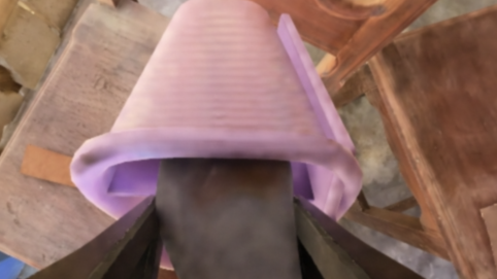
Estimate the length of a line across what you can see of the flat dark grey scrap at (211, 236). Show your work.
Physical span ≈ 4.3 cm
Edges: (163, 241), (295, 228)
Span in pixels = √((295 − 163)² + (241 − 228)²) = 133 px
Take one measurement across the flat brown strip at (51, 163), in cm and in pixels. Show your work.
Physical span ≈ 4.2 cm
Edges: (47, 180), (55, 152)
Span in pixels = √((55 − 47)² + (180 − 152)²) = 29 px
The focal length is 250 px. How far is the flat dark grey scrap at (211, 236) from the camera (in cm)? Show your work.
Depth = focal length × physical span ÷ span in pixels = 250 × 4.3 ÷ 133 = 8.1 cm
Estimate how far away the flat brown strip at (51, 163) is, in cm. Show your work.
Depth = focal length × physical span ÷ span in pixels = 250 × 4.2 ÷ 29 = 36.2 cm
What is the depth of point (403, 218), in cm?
58.5
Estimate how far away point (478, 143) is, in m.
0.407
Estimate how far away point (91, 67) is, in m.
0.398
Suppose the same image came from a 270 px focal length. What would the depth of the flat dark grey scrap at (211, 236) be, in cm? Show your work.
Depth = focal length × physical span ÷ span in pixels = 270 × 4.3 ÷ 133 = 8.7 cm
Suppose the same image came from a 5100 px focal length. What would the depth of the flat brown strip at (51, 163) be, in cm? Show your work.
Depth = focal length × physical span ÷ span in pixels = 5100 × 4.2 ÷ 29 = 738.6 cm
